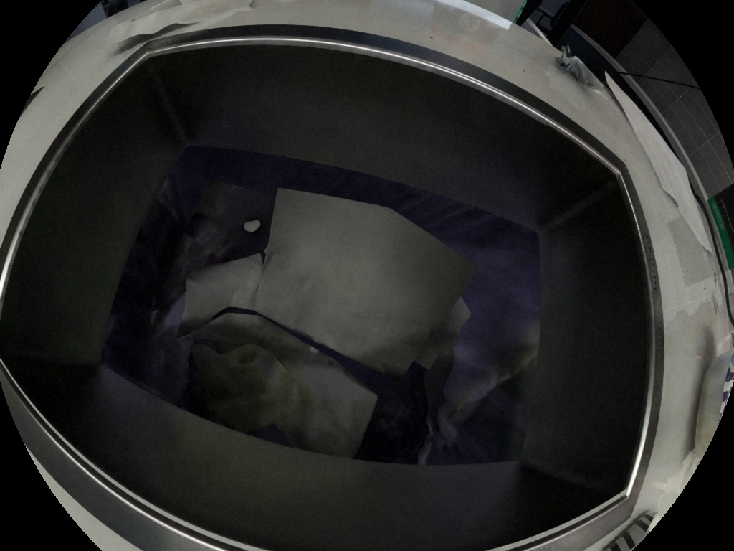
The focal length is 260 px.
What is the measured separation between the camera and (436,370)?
1.104ft

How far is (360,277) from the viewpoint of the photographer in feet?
0.718

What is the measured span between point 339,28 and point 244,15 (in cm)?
6.2

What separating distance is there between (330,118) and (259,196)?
163mm

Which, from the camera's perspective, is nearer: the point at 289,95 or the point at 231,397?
the point at 289,95

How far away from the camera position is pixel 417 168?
13.4 cm

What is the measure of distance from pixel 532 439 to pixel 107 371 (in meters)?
0.240

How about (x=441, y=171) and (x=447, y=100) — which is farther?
(x=441, y=171)

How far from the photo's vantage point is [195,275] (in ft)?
0.619

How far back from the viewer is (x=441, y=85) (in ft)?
0.270

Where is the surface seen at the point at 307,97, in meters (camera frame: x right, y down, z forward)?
(-0.027, -0.081, 0.099)

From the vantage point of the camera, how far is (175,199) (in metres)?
0.225

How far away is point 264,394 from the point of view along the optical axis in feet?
0.679

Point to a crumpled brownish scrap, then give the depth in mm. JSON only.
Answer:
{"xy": [249, 379], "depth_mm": 209}

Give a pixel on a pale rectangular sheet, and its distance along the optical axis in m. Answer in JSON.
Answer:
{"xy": [368, 255], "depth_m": 0.225}

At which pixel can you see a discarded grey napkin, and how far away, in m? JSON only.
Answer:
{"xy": [343, 407], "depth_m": 0.203}

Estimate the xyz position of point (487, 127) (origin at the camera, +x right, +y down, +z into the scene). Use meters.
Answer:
(0.054, -0.066, 0.095)

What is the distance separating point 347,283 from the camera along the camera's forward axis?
0.217m

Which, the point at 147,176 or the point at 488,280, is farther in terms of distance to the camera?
the point at 488,280

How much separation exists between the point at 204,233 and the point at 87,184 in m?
0.161

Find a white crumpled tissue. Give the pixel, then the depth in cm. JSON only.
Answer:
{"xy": [244, 3], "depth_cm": 8.5}
